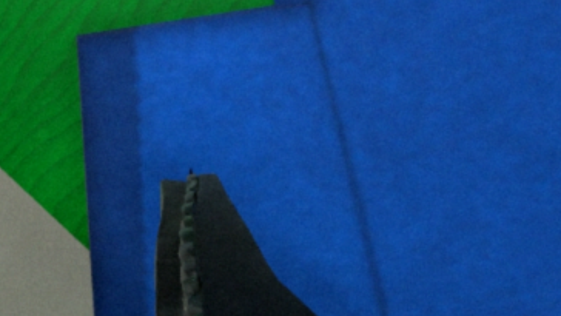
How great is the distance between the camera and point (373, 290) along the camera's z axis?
0.382ft

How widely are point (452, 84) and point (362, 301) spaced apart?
0.05m

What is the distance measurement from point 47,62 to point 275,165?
5.9 centimetres

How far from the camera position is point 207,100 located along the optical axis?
0.358 ft

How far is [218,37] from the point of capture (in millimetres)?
106

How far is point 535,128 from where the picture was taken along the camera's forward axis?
0.11 metres

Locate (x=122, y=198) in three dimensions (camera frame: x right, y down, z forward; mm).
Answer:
(-36, 9, 114)

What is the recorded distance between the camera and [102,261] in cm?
11.8

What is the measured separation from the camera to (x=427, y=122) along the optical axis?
10.9 cm

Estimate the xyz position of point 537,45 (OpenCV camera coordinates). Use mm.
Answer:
(48, -22, 105)

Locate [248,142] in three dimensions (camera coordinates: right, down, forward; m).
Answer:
(-0.007, -0.003, 0.111)

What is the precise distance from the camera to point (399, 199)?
112 mm

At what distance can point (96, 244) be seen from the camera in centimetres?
11.7

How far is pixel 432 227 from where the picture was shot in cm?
11.3
